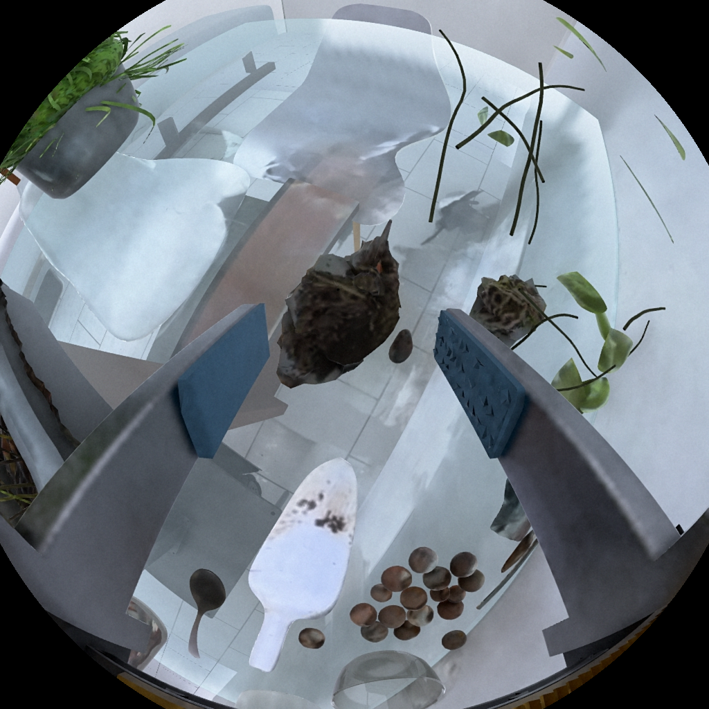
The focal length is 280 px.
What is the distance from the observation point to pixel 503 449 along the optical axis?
5.1 cm

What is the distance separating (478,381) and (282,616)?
0.811ft

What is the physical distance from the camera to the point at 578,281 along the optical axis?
0.156 metres

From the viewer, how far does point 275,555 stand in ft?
0.536

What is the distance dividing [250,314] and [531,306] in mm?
174

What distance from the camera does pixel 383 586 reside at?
0.501ft

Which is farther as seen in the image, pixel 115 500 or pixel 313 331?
pixel 313 331

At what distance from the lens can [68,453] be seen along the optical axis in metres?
0.087

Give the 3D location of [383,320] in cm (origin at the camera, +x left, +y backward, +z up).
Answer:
(-1.7, -16.2, 2.0)

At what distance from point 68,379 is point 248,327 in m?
0.235

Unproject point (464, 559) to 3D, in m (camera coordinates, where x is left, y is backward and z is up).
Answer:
(-0.081, -0.154, -0.152)

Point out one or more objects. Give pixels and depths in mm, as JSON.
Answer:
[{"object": "small plant", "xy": [503, 318], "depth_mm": 167}, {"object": "white plastic trowel", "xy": [325, 529], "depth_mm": 171}, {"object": "potted grass-like plant", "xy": [151, 115], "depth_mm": 197}]

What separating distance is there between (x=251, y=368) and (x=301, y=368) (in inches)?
3.63

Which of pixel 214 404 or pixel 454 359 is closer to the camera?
pixel 214 404

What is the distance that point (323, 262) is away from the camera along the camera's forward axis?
0.555 feet

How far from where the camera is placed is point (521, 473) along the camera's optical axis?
4.3cm

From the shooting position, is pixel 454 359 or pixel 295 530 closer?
pixel 454 359

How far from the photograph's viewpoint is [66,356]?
17.9 centimetres
